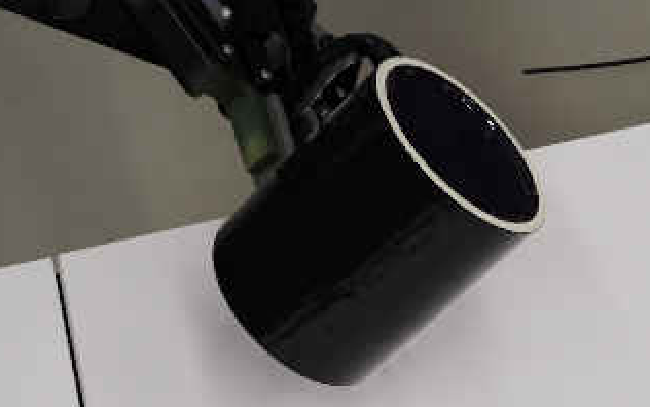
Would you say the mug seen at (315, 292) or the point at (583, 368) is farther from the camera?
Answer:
The point at (583, 368).
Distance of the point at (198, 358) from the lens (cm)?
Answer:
55.4 cm.
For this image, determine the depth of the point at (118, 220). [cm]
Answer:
151.5 cm.
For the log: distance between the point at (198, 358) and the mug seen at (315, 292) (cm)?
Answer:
11.2 cm.
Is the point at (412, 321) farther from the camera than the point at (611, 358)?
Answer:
No.
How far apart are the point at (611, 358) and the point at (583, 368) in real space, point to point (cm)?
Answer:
1.4 cm.
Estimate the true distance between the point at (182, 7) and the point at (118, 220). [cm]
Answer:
101.3 cm.
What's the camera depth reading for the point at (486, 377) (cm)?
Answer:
54.8 cm.
